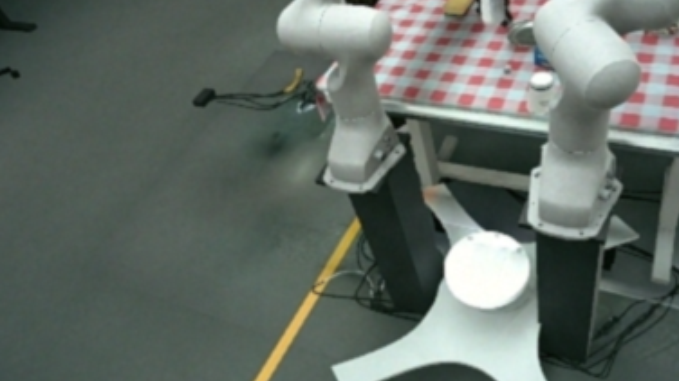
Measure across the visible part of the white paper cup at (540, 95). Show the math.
Real span ~ 10.7 cm
Opposite edges: (539, 115), (543, 70)
Span in the image = sqrt((543 - 539)**2 + (115 - 70)**2) = 45 px
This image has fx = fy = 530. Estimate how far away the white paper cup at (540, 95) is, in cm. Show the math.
Depth = focal length * real span / span in the image = 530 * 10.7 / 45 = 126.0 cm
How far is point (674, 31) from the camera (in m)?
1.40
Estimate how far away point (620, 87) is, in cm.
80.7
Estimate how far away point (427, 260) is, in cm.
165.9
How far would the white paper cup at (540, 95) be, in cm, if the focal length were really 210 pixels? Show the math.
Depth = focal length * real span / span in the image = 210 * 10.7 / 45 = 49.9 cm
